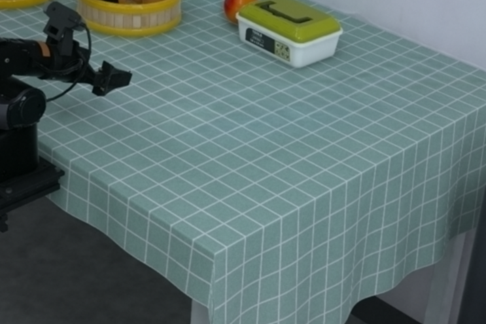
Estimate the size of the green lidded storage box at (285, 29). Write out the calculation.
Actual size ≈ 20.8 cm
Opposite edges: (240, 9), (334, 51)
Apparent size = sqrt((334 - 240)^2 + (51 - 9)^2) = 103 px
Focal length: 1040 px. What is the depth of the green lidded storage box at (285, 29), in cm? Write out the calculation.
Depth = focal length * actual size / apparent size = 1040 * 20.8 / 103 = 210.0 cm
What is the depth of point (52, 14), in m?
1.637
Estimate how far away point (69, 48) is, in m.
1.632
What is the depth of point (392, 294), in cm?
245.2
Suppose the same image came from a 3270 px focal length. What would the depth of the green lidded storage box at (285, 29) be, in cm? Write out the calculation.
Depth = focal length * actual size / apparent size = 3270 * 20.8 / 103 = 660.3 cm
